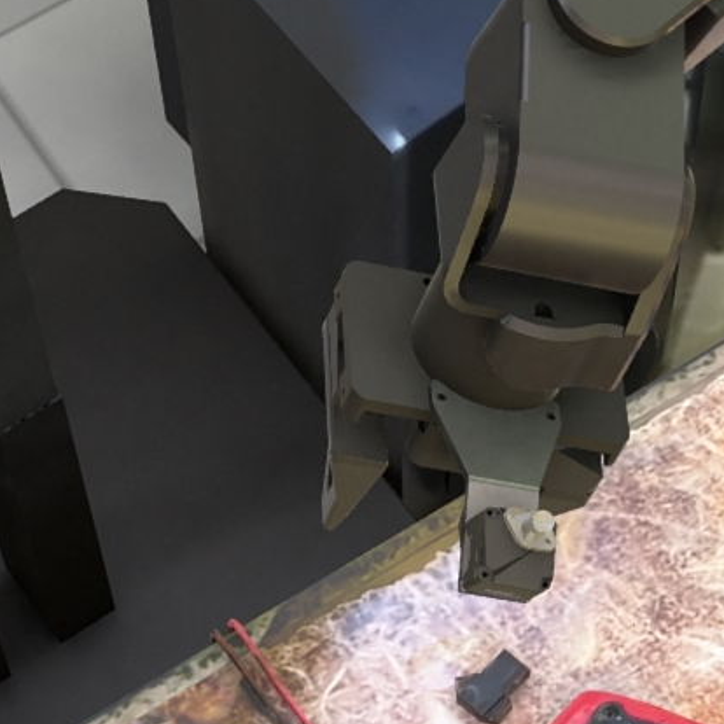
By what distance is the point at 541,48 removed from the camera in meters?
0.964

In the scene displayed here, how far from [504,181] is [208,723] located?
1.634 ft

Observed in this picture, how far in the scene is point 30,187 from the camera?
2724mm

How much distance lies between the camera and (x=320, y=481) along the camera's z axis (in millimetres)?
2294

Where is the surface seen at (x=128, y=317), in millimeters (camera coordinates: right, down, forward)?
(-187, -36, 2367)

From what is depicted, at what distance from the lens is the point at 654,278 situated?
3.213 ft

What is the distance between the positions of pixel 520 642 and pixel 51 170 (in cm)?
141.6

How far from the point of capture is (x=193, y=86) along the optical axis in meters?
2.198

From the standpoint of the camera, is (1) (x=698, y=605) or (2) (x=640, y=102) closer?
(2) (x=640, y=102)

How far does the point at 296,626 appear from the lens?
140.5 centimetres

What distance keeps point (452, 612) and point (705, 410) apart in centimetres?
16.5

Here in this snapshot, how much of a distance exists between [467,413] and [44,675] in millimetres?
1264

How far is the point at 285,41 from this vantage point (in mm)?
1955

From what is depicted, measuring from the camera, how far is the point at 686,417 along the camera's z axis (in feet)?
4.765

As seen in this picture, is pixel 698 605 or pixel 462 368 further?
pixel 698 605

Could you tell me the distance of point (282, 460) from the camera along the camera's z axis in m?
2.303

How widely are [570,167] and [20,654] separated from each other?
1.352 meters

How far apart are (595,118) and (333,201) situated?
1.112m

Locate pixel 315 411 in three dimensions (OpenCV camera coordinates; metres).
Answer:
(-0.036, 0.039, 2.323)

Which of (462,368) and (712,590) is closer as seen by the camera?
(462,368)

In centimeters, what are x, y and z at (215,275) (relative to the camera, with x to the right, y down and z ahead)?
(-11.8, -7.0, 238.4)
